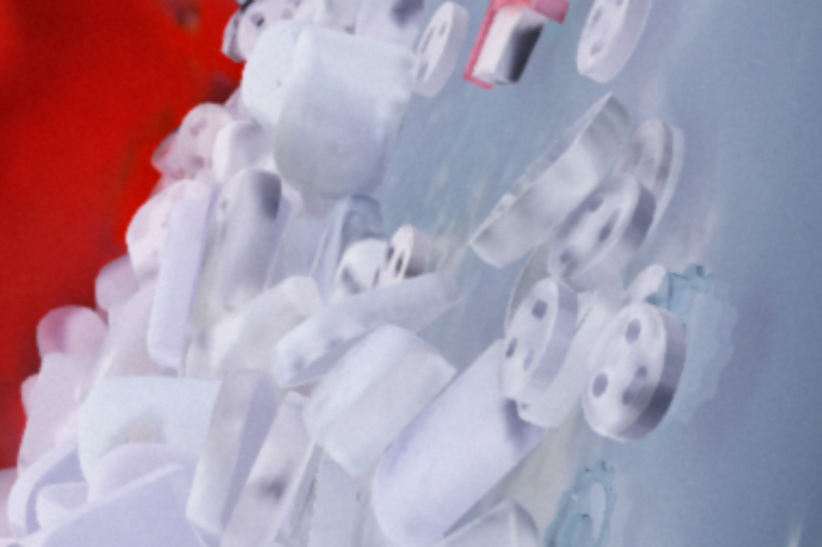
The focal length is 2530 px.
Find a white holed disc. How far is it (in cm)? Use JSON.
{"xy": [587, 234], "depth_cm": 34.5}
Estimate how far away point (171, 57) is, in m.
0.602
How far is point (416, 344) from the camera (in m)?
0.379
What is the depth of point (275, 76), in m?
0.503
